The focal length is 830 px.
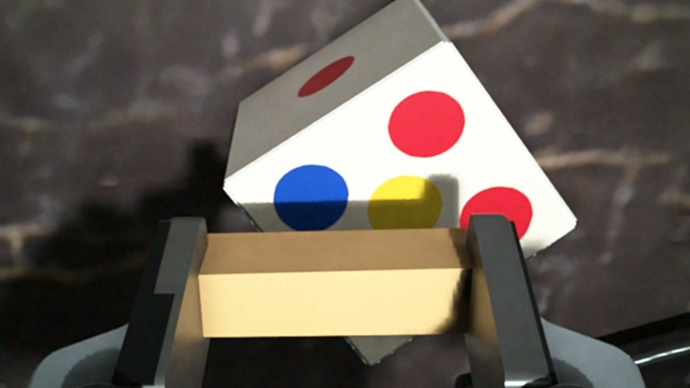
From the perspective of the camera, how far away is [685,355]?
24.0 centimetres

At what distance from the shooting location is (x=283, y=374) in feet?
0.839

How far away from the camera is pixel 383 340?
0.185 m

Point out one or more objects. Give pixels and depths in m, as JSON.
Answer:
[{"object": "wooden block", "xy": [358, 291], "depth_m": 0.135}]

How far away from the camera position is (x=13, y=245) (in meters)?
0.233

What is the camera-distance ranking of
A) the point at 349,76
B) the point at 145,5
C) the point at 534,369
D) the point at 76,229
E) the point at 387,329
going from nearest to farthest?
the point at 534,369, the point at 387,329, the point at 349,76, the point at 145,5, the point at 76,229

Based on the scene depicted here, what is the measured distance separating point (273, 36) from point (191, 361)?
109mm

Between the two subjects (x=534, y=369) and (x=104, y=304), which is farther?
(x=104, y=304)

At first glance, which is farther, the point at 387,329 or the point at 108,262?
the point at 108,262

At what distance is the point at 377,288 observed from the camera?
5.30 inches

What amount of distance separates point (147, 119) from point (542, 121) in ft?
0.349

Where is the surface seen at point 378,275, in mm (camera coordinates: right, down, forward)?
(5, 13, 134)

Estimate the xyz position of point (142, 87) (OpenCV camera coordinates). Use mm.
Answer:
(-53, -28, 217)

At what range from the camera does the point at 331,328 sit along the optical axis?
0.137 metres

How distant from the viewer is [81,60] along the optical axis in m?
0.213

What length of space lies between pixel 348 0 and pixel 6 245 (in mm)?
117

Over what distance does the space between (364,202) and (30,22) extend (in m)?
0.101

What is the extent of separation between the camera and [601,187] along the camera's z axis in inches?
9.30
